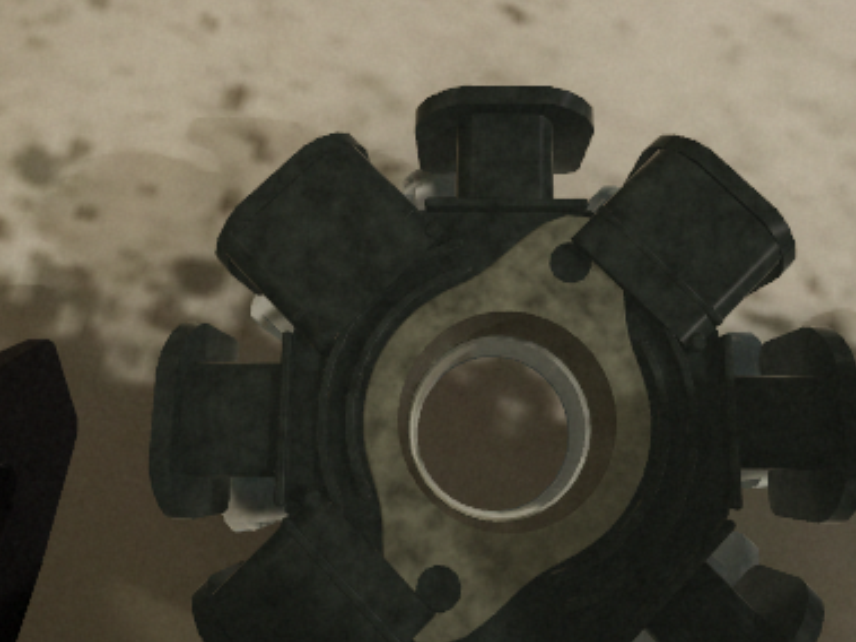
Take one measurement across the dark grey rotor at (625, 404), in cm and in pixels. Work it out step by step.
Physical size ≈ 6.9 cm
Edge pixels: (262, 542), (831, 327)
Size in pixels = sqrt((831 - 262)^2 + (542 - 327)^2) = 608 px
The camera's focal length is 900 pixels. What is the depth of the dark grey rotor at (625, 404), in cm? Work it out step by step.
Depth = focal length * physical size / size in pixels = 900 * 6.9 / 608 = 10.2 cm
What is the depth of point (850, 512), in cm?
9.9
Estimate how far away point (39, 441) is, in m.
0.101
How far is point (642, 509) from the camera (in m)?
0.098
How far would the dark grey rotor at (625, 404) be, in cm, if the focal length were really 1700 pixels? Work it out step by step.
Depth = focal length * physical size / size in pixels = 1700 * 6.9 / 608 = 19.3 cm
